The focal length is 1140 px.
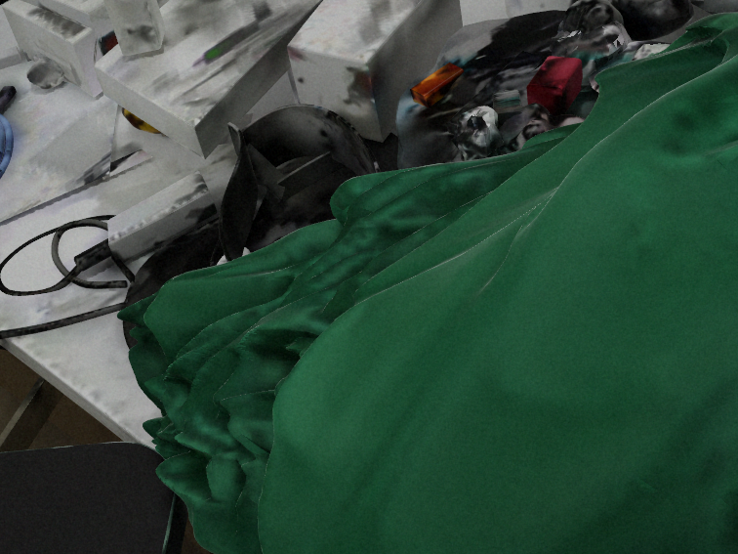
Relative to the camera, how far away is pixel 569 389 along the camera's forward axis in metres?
0.490

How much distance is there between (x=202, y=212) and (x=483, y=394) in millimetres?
462

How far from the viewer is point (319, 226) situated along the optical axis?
72.4cm

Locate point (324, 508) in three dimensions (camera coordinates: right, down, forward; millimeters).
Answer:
(-22, 113, 554)

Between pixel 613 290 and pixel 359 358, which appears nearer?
pixel 613 290

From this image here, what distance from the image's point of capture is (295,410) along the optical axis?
0.573 meters

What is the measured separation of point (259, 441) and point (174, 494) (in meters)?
0.100

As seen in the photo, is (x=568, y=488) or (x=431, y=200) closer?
(x=568, y=488)

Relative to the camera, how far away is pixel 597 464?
1.591 feet

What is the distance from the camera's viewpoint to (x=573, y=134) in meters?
0.673

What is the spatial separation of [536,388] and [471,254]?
0.323ft

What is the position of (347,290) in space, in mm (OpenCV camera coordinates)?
(-12, 8, 645)

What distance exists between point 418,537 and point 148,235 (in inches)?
17.80

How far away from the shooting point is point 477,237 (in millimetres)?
609

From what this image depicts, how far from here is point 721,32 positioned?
660 millimetres

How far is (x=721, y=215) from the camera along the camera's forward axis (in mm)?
483

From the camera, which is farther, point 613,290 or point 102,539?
point 102,539

